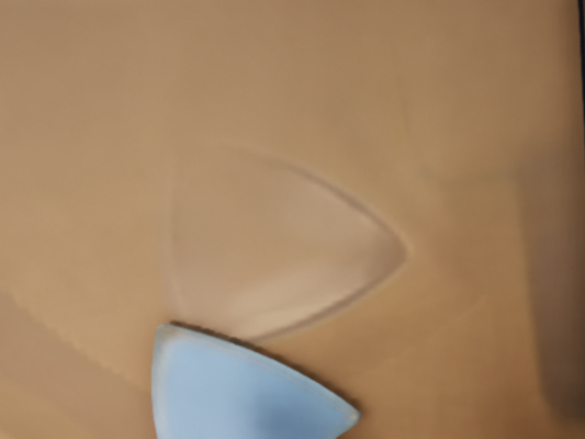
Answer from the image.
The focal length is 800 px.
[INFO] sensor-to-point at (352, 423) distance: 14.5 cm
[INFO] depth at the point at (322, 411): 14.4 cm
[INFO] distance camera to the point at (245, 409): 14.3 cm
[INFO] depth at the point at (277, 395): 14.2 cm
[INFO] distance camera to the point at (189, 393): 14.1 cm
[INFO] the point at (179, 360) camera distance: 13.8 cm
